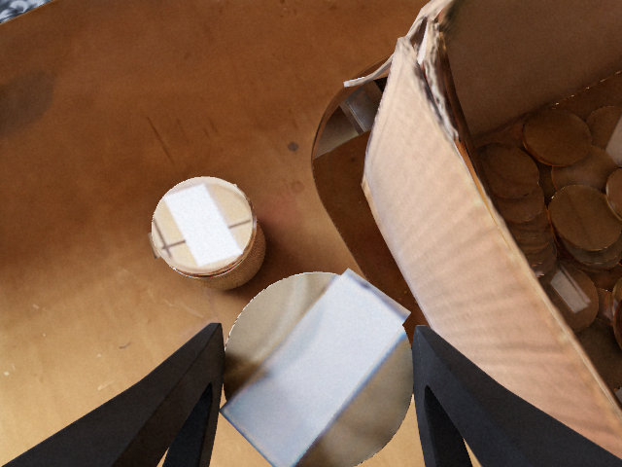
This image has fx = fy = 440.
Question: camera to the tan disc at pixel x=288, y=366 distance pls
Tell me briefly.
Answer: About 11.5 centimetres.

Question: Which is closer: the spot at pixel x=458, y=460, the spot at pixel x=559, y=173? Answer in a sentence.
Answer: It looks like the spot at pixel x=458, y=460 is nearer.

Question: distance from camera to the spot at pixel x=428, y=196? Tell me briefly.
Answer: 17.0 centimetres from the camera.

